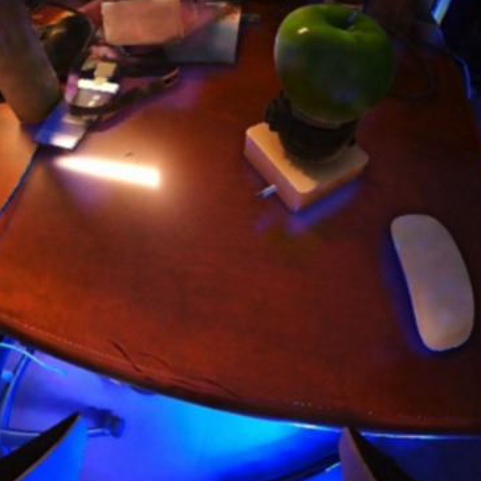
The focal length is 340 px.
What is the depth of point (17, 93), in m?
0.28
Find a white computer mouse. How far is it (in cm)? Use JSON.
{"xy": [437, 323], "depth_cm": 20.8}
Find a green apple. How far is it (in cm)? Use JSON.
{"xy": [333, 54], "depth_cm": 15.4}
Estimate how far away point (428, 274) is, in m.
0.22
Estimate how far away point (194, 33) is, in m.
0.37
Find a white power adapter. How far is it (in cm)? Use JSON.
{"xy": [260, 147], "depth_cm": 25.6}
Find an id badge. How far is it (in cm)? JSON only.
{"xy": [56, 131], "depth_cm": 30.5}
